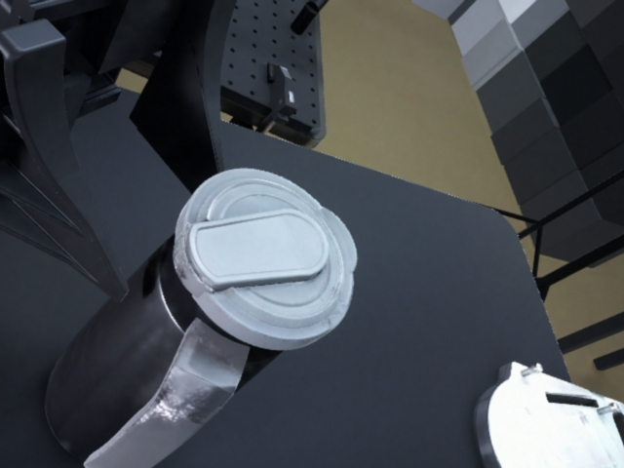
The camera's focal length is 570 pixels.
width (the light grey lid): 8.5 centimeters
